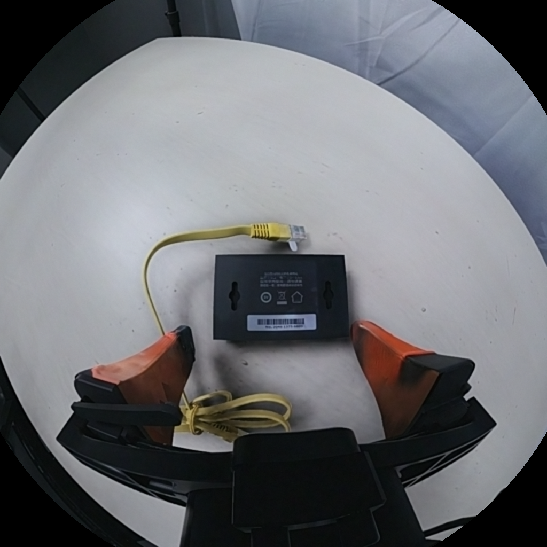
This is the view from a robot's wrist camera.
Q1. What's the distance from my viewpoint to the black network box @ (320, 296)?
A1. 5.1 in

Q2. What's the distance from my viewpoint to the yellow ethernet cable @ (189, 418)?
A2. 4.2 in

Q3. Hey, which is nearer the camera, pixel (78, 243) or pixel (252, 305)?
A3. Pixel (252, 305)

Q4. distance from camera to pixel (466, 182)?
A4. 7.4 in

